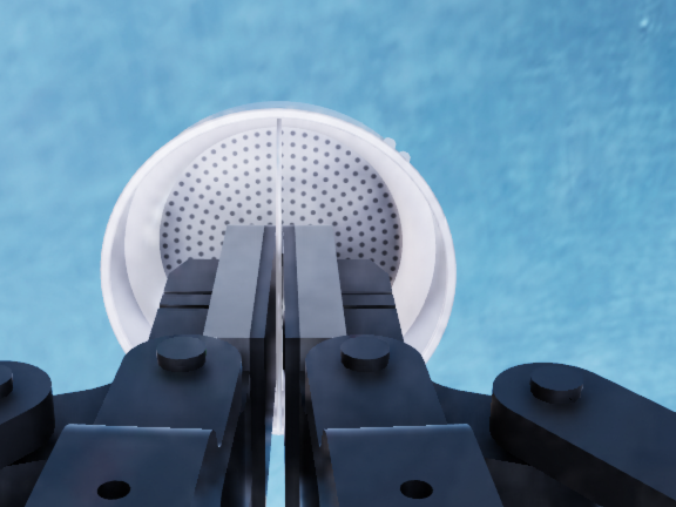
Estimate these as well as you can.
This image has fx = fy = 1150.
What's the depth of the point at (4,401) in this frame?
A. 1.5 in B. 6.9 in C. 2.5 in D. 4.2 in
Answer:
D
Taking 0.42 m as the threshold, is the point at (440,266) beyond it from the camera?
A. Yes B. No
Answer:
B
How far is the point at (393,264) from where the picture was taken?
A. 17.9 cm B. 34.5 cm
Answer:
A
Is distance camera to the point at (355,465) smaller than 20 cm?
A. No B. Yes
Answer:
B
